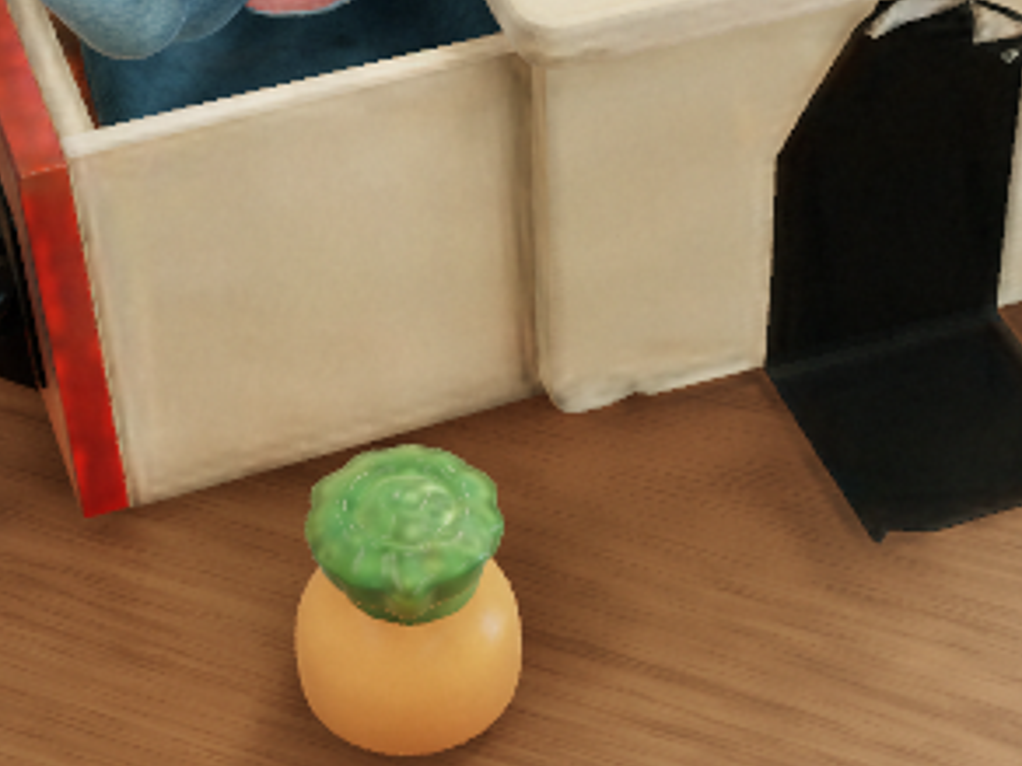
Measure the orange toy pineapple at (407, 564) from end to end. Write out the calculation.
True span ≈ 5.2 cm
Edges: (407, 445), (407, 754)
Span in pixels = 754 - 445 = 309 px
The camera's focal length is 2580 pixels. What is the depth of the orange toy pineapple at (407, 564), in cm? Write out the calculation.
Distance = focal length · true span / span in pixels = 2580 · 5.2 / 309 = 43.4 cm
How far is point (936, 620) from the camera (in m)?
0.453
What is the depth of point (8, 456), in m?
0.488
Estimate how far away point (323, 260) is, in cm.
45.4
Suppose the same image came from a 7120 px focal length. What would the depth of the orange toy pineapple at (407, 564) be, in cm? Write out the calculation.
Distance = focal length · true span / span in pixels = 7120 · 5.2 / 309 = 119.8 cm
